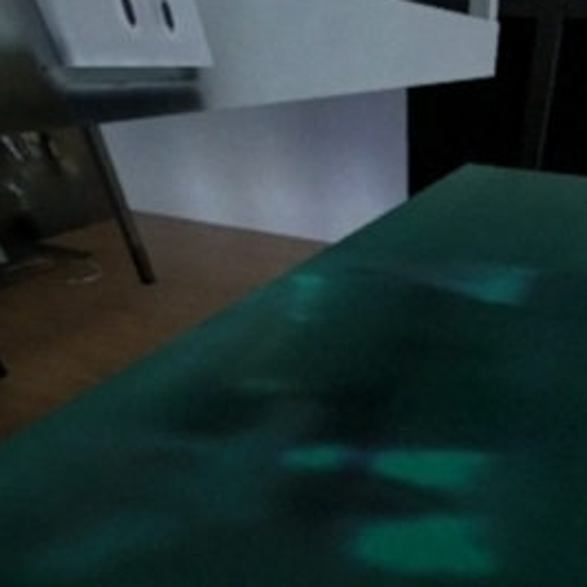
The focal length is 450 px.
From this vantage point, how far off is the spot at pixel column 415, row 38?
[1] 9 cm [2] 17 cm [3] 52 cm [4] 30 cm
3

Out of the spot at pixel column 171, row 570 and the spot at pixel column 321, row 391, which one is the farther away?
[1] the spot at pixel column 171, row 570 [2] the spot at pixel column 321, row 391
2

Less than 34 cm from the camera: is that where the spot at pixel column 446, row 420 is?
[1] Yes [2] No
1

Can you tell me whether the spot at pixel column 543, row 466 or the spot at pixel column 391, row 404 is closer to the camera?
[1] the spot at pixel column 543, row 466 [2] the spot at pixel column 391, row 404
1

